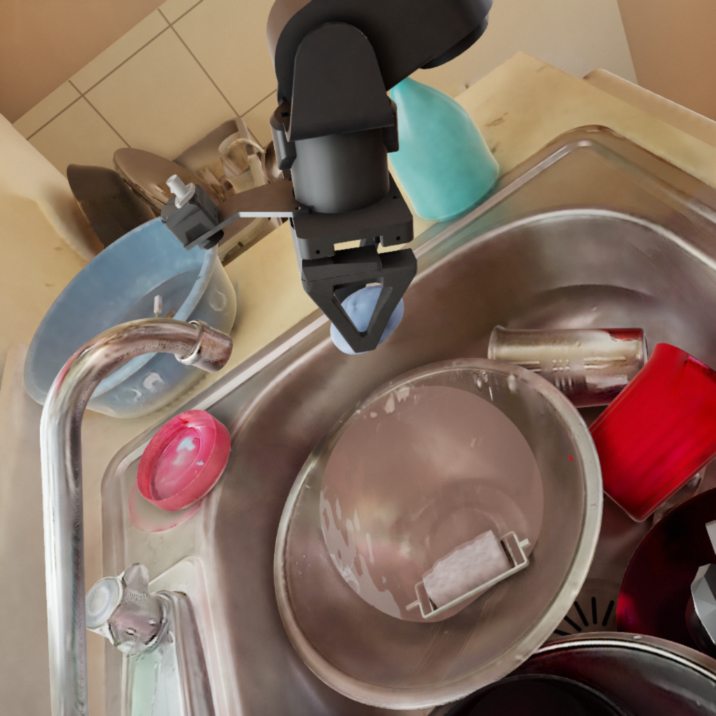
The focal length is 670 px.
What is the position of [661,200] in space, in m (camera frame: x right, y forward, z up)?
(0.224, 0.494, 0.116)

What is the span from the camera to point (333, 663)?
48.3 centimetres

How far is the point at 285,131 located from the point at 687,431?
327 millimetres

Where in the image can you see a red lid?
(166, 470)

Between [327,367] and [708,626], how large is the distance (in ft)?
1.621

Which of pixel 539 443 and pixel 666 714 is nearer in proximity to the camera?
pixel 666 714

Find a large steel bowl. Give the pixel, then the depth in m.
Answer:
[359, 596], 0.564 m

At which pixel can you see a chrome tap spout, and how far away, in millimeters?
(63, 587), 327 millimeters

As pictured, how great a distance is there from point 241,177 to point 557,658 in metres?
0.922

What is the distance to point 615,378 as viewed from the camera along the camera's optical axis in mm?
531

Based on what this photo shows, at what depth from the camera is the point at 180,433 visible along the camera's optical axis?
617 millimetres

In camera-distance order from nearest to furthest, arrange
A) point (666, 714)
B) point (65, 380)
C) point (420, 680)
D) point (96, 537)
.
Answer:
point (65, 380) < point (666, 714) < point (420, 680) < point (96, 537)

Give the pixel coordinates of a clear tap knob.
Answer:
(121, 610)

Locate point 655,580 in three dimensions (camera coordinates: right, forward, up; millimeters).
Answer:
(201, 454, -151)

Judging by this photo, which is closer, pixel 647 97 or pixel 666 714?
pixel 666 714

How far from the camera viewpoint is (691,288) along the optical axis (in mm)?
490

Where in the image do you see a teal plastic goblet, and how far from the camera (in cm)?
(436,157), 56.2 cm

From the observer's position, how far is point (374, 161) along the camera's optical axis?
370mm

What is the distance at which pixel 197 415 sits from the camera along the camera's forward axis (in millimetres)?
603

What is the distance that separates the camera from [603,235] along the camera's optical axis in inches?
20.93

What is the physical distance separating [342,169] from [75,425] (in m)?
0.189

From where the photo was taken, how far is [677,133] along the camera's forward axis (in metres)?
0.523
